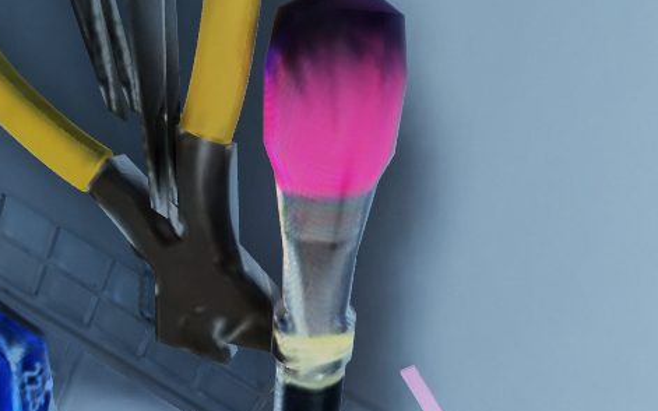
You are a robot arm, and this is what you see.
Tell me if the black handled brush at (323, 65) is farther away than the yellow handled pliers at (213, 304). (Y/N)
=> N
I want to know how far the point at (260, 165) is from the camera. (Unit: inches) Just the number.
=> 4.0
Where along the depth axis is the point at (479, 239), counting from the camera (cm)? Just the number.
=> 9.8
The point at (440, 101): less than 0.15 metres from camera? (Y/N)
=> Y
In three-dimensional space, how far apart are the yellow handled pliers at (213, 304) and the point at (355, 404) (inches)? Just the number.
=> 1.5
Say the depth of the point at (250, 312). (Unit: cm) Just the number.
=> 10.2
